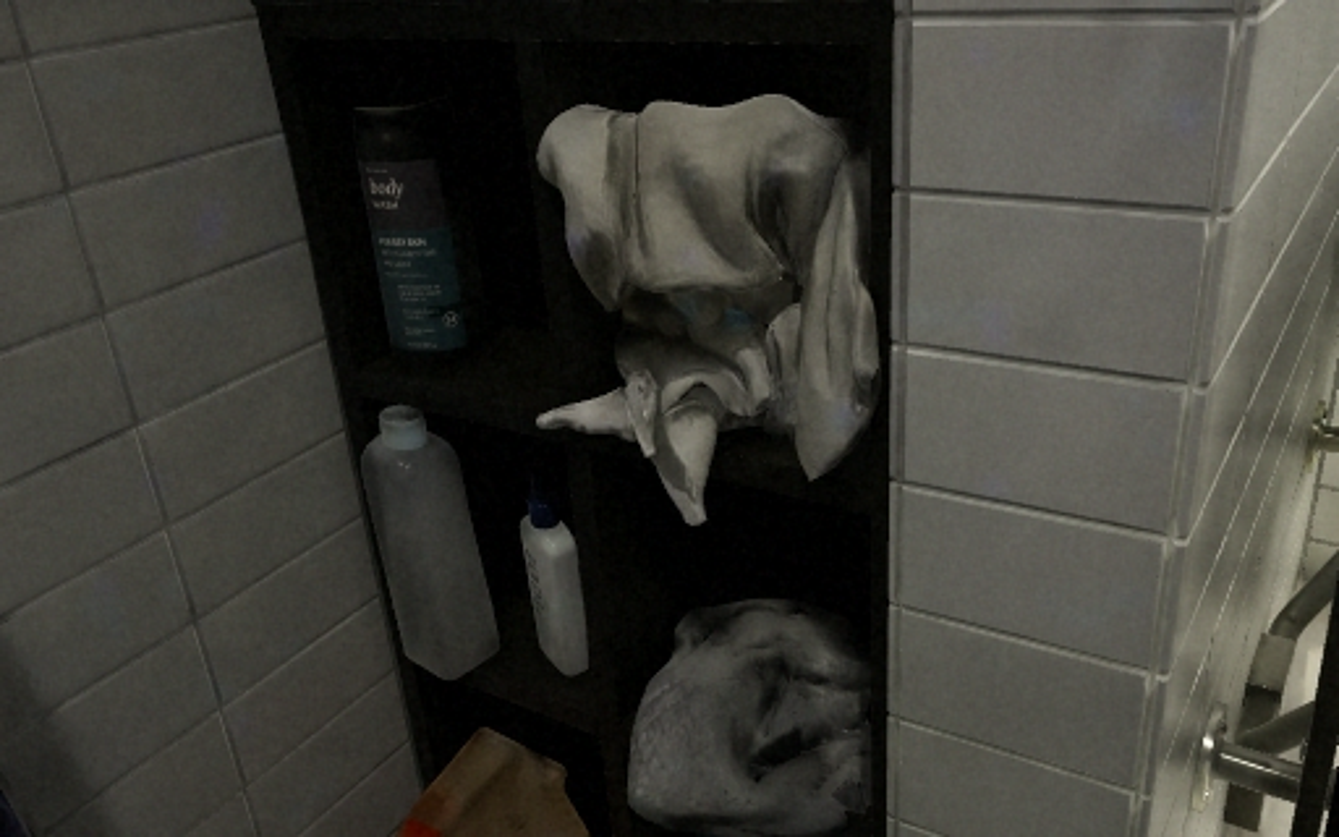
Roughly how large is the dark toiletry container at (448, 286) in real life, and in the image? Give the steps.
True span ≈ 18.0 cm
Opposite edges: (401, 102), (442, 363)
Span in the image = sqrt((442 - 401)^2 + (363 - 102)^2) = 264 px
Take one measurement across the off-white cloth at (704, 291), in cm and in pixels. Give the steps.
True span ≈ 19.3 cm
Opposite edges: (696, 105), (711, 454)
Span in the image = sqrt((711 - 696)^2 + (454 - 105)^2) = 349 px
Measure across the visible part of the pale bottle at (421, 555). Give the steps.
True span ≈ 7.0 cm
Opposite edges: (384, 564), (475, 544)
Span in the image = sqrt((475 - 384)^2 + (564 - 544)^2) = 93 px
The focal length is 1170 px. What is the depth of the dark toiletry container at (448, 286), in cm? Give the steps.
Depth = focal length * true span / span in the image = 1170 * 18.0 / 264 = 79.8 cm
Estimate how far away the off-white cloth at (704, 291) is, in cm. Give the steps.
Depth = focal length * true span / span in the image = 1170 * 19.3 / 349 = 64.7 cm
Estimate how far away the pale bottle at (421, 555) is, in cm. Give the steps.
Depth = focal length * true span / span in the image = 1170 * 7.0 / 93 = 88.1 cm
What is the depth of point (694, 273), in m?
0.61
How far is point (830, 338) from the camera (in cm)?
58.9
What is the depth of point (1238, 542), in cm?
72.2
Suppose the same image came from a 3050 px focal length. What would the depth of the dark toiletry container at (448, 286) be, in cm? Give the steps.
Depth = focal length * true span / span in the image = 3050 * 18.0 / 264 = 208.0 cm
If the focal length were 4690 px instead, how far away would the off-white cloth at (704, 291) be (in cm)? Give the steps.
Depth = focal length * true span / span in the image = 4690 * 19.3 / 349 = 259.4 cm
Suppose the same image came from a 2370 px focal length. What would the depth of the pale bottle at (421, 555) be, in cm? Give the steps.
Depth = focal length * true span / span in the image = 2370 * 7.0 / 93 = 178.4 cm
